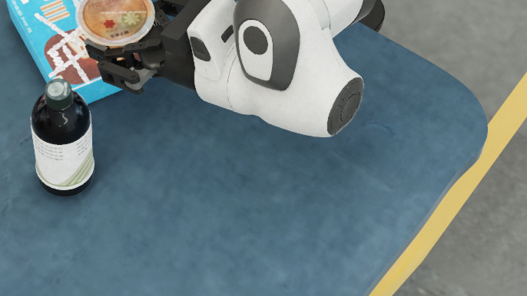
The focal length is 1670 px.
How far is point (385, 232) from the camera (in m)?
1.95
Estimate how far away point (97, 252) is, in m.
1.91
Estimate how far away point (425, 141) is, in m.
2.02
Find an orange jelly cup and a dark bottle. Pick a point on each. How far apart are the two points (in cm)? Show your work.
Orange jelly cup: pixel (108, 22), depth ≈ 191.3 cm
Dark bottle: pixel (62, 131), depth ≈ 183.8 cm
Offset across the image ≈ 12.8 cm
Depth offset = 191.3 - 183.8 = 7.5 cm
Distance = sqrt(offset across the image^2 + depth offset^2) = sqrt(12.8^2 + 7.5^2) = 14.8 cm
